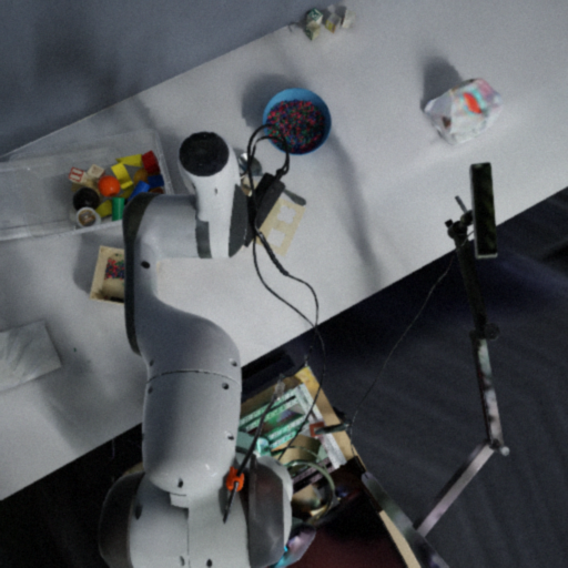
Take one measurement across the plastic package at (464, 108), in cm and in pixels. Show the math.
Physical span ~ 14.1 cm
Edge pixels: (452, 87), (481, 134)
Span in the image = sqrt((481 - 452)**2 + (134 - 87)**2) = 55 px
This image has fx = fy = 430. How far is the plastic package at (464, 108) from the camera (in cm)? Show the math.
Distance = focal length * physical span / span in the image = 430 * 14.1 / 55 = 110.2 cm
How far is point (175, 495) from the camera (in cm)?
44.8
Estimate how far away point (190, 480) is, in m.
0.423
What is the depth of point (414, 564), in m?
1.163
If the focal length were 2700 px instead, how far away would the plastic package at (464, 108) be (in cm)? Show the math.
Distance = focal length * physical span / span in the image = 2700 * 14.1 / 55 = 692.2 cm
